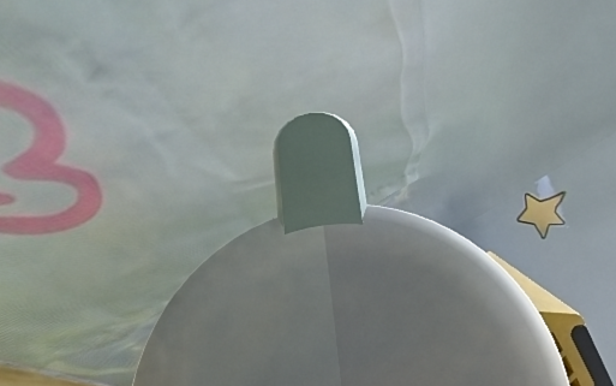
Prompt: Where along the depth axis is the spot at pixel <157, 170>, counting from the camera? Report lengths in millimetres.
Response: 326 millimetres

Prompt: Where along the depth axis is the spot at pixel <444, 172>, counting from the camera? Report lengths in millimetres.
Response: 534 millimetres

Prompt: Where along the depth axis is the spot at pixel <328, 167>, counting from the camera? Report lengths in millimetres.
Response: 104 millimetres

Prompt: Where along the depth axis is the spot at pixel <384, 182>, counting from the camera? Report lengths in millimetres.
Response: 494 millimetres

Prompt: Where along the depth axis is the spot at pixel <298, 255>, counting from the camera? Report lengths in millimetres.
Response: 96 millimetres

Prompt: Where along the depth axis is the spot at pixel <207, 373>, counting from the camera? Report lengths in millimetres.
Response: 89 millimetres

